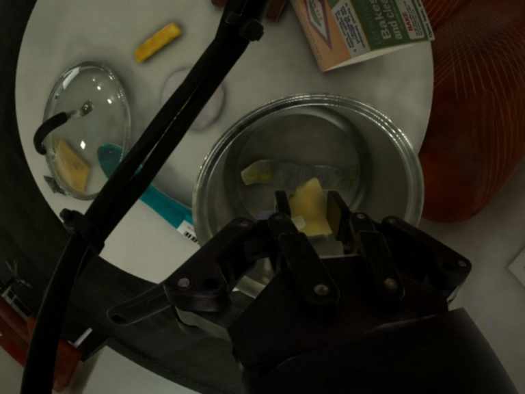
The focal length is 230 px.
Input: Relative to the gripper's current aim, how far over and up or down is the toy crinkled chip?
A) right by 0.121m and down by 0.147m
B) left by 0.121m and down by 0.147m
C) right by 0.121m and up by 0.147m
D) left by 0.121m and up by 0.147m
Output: D)
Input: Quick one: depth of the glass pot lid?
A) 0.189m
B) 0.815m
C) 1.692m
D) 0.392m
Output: A)
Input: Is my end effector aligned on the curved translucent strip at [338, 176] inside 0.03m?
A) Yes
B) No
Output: B)
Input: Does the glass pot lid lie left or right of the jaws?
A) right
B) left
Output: B)
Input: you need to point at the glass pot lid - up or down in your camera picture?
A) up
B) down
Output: A)
